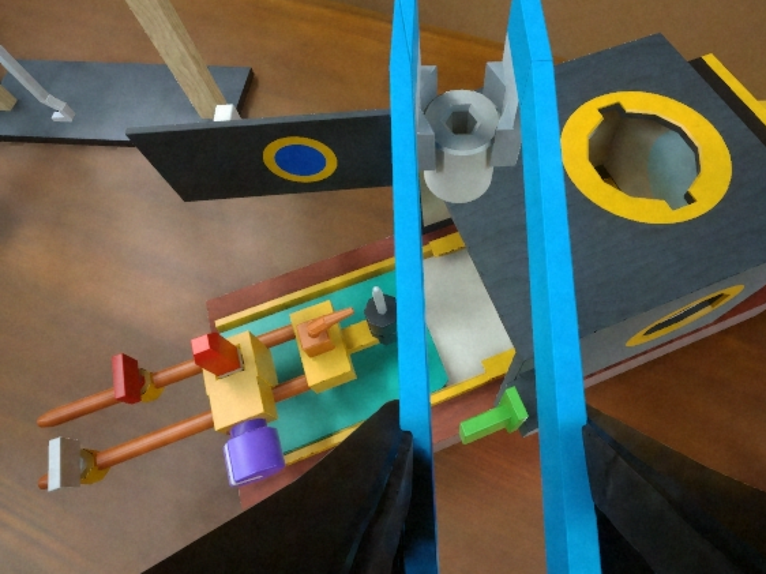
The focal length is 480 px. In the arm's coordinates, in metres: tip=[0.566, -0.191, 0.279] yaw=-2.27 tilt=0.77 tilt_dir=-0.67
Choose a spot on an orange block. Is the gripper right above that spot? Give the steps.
Orange block: pixel (318, 337)
Spot straight below the gripper: (459, 487)
Offset right in the image ~ -0.074 m
Offset up in the image ~ 0.067 m
Image right, in the arm's axes = (cos(yaw), sin(yaw)) = (cos(-2.27), sin(-2.27)) = (-0.644, -0.765)
Image up, in the arm's axes = (-sin(yaw), cos(yaw)) = (0.765, -0.644)
Move = offset right * image right + offset up * image up = -0.074 * (-0.644, -0.765) + 0.067 * (0.765, -0.644) = (0.099, 0.013) m
New position = tip + move = (0.566, -0.191) + (0.099, 0.013) = (0.665, -0.178) m
Length of the move = sqrt(0.099**2 + 0.013**2) = 0.100 m
Lined up (within 0.02 m)? 0.100 >= 0.02, so no
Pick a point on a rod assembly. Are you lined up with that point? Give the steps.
Rod assembly: pixel (259, 397)
Spot straight below the gripper: (459, 487)
Offset right in the image ~ -0.099 m
Offset up in the image ~ 0.037 m
Image right, in the arm's axes = (cos(yaw), sin(yaw)) = (cos(-2.27), sin(-2.27)) = (-0.644, -0.765)
Image up, in the arm's axes = (-sin(yaw), cos(yaw)) = (0.765, -0.644)
Move = offset right * image right + offset up * image up = -0.099 * (-0.644, -0.765) + 0.037 * (0.765, -0.644) = (0.092, 0.052) m
New position = tip + move = (0.566, -0.191) + (0.092, 0.052) = (0.658, -0.139) m
Length of the move = sqrt(0.092**2 + 0.052**2) = 0.106 m
Lined up (within 0.02 m)? 0.106 >= 0.02, so no
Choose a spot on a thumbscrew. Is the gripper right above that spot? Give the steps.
Thumbscrew: pixel (251, 450)
Spot straight below the gripper: (459, 487)
Offset right in the image ~ -0.098 m
Offset up in the image ~ 0.011 m
Image right, in the arm's axes = (cos(yaw), sin(yaw)) = (cos(-2.27), sin(-2.27)) = (-0.644, -0.765)
Image up, in the arm's axes = (-sin(yaw), cos(yaw)) = (0.765, -0.644)
Move = offset right * image right + offset up * image up = -0.098 * (-0.644, -0.765) + 0.011 * (0.765, -0.644) = (0.072, 0.068) m
New position = tip + move = (0.566, -0.191) + (0.072, 0.068) = (0.638, -0.123) m
Length of the move = sqrt(0.072**2 + 0.068**2) = 0.099 m
Lined up (within 0.02 m)? 0.099 >= 0.02, so no
